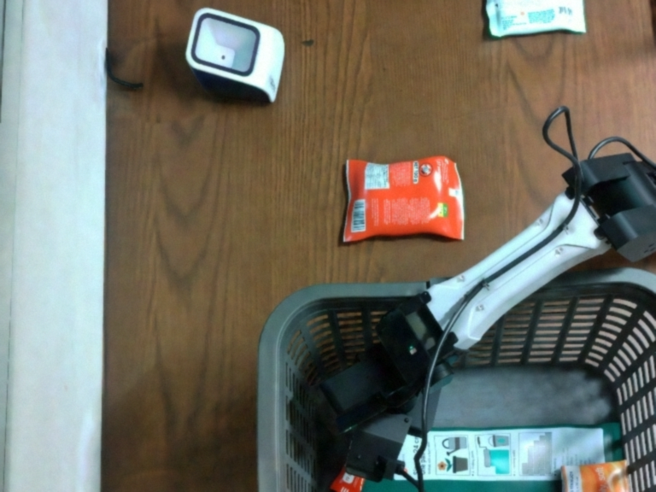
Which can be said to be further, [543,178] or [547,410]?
[543,178]

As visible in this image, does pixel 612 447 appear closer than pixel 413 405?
No

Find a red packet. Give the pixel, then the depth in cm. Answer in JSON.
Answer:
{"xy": [406, 188], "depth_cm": 160.9}

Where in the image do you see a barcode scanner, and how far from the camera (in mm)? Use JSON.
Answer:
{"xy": [245, 54], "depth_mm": 1656}

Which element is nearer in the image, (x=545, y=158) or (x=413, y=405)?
(x=413, y=405)

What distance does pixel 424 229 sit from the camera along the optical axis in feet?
5.238

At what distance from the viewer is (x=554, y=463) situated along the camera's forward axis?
1.478 meters

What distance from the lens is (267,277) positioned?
1611 millimetres

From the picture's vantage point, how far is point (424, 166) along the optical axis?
1613 millimetres

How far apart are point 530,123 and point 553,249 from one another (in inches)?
19.26

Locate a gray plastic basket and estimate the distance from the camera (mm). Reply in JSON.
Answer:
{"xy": [478, 401], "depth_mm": 1517}

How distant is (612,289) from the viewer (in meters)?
1.308

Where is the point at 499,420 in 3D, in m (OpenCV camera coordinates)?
(0.202, 0.206, 1.508)

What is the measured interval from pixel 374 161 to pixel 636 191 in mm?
483

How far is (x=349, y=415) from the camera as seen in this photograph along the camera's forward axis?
1.288 meters

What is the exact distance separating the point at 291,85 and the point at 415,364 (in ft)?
1.899

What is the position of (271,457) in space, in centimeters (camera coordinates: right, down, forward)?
(-5.6, 20.8, 125.4)

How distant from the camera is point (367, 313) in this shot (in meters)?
1.339

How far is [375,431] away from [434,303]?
211mm

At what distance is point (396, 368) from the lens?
128.8 cm
